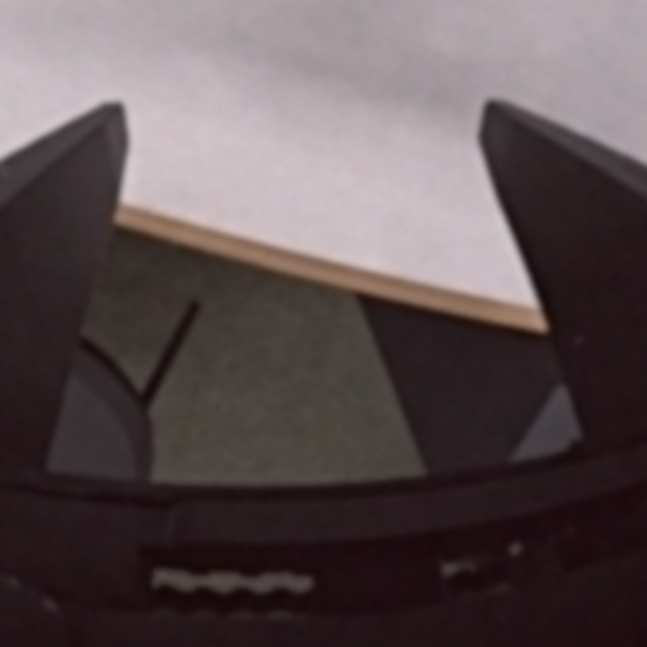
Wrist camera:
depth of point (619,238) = 7.4 cm
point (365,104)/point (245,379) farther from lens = point (245,379)
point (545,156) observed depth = 8.7 cm
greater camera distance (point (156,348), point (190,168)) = point (156,348)
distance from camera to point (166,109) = 20.2 cm
